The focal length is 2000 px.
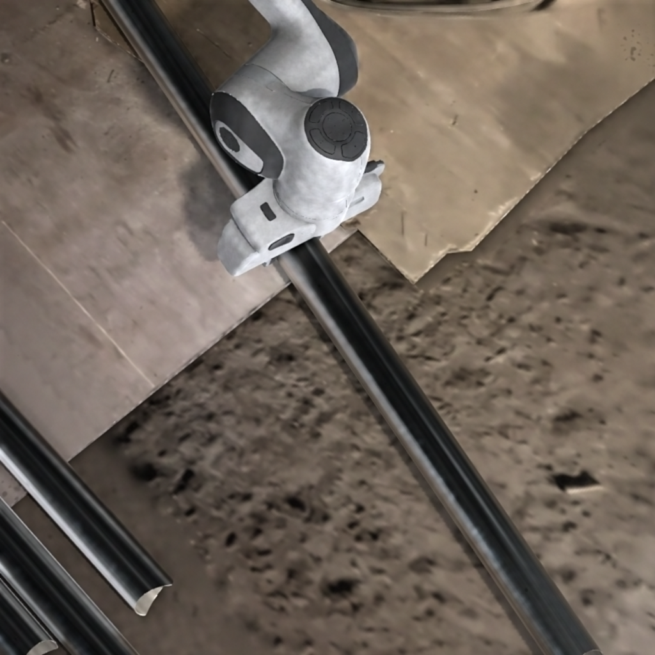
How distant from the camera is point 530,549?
2179 millimetres

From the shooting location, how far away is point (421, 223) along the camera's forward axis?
2386 millimetres

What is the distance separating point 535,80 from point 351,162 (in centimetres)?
50.3

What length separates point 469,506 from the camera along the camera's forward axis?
7.158 ft

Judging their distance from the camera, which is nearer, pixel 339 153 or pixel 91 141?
pixel 339 153

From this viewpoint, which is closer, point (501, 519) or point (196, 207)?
point (501, 519)

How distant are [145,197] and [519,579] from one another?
633mm

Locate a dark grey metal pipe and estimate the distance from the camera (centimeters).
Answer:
(526, 598), 215.0 centimeters

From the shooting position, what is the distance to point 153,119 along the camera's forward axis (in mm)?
2407

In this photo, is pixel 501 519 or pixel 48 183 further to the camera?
pixel 48 183

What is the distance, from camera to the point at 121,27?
2.400 meters

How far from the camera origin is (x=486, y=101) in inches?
97.09

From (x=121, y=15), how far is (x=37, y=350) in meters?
0.424

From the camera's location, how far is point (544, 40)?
251.3 cm

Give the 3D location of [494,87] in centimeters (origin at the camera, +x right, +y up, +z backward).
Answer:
(20.6, 29.6, -247.5)

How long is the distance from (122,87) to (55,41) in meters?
0.101

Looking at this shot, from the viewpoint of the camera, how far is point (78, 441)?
7.338 feet

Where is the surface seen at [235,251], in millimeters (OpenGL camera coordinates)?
(-102, 83, -2204)
